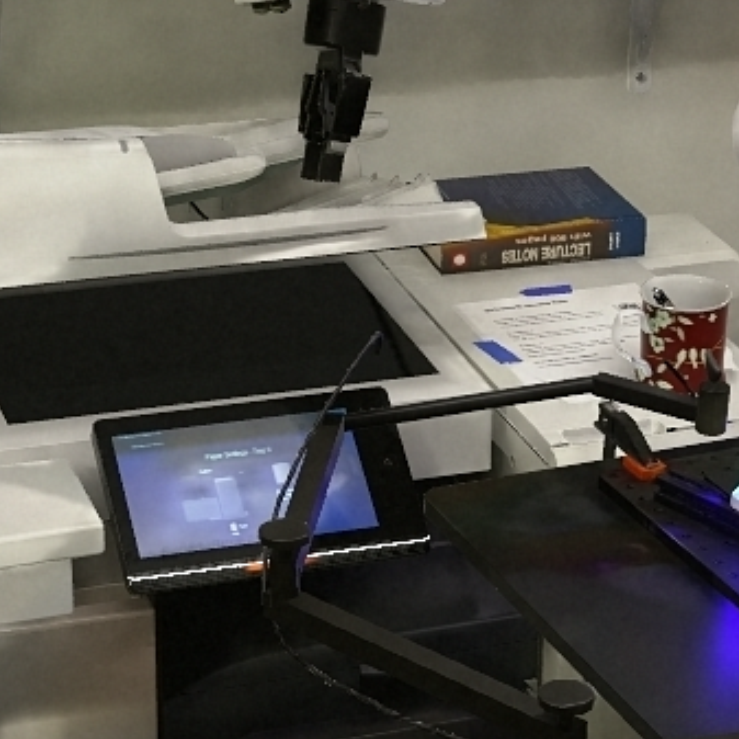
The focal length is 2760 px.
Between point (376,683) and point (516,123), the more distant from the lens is point (516,123).
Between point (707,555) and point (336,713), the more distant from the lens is point (336,713).
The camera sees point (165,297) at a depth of 2.91m.
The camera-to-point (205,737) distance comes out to 2.62m.
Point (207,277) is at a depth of 2.96m.
